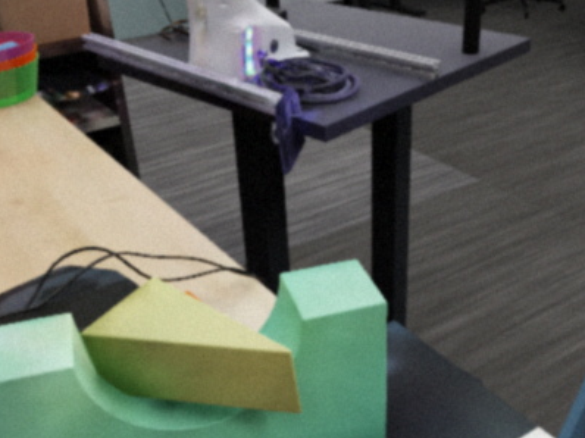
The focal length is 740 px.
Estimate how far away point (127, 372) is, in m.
0.284
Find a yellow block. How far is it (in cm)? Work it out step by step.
Pixel: (171, 349)
Endpoints: (103, 315), (281, 411)
Size in the image = √((281 − 103)² + (411 − 315)²) = 202 px
Real size ≈ 7.6 cm
Depth = focal length × real size / size in the image = 740 × 7.6 / 202 = 27.8 cm
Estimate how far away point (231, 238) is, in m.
2.695
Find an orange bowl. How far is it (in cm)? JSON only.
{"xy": [28, 59], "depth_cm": 90.0}
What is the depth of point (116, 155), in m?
2.354
